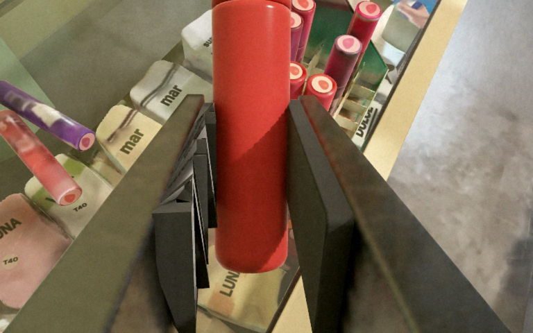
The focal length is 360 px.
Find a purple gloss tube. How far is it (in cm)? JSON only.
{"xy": [10, 96], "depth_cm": 26.1}
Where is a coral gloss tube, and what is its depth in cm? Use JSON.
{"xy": [12, 126], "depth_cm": 24.9}
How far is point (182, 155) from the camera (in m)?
0.052
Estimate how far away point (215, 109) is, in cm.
7.6
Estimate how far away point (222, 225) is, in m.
0.077
